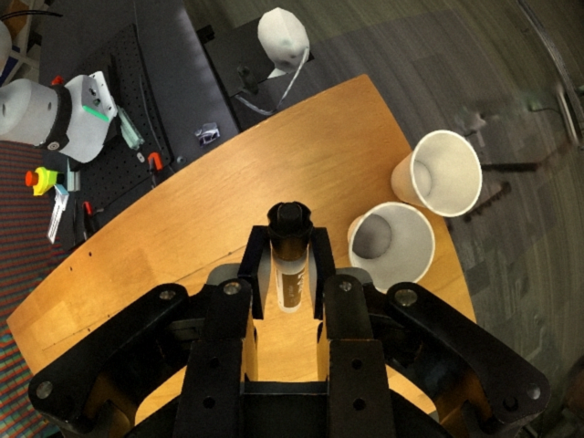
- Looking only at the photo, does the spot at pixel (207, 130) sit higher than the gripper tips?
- Yes.
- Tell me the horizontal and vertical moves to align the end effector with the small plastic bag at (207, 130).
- That's 16.0cm left and 1.5cm up.
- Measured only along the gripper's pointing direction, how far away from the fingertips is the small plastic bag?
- That'd be 38.4cm.
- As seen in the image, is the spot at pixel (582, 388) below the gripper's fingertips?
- Yes.
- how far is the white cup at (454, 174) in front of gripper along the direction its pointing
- 16.3cm in the pointing direction.
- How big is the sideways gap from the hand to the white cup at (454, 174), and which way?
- Looks like 19.8cm right.
